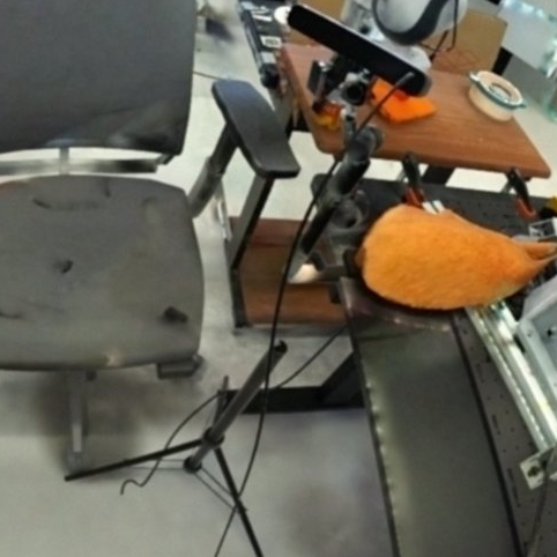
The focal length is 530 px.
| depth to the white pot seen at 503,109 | 1.13 m |
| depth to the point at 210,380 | 1.40 m |
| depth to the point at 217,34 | 2.55 m |
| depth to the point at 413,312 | 0.74 m |
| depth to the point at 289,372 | 1.49 m |
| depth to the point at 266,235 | 1.69 m |
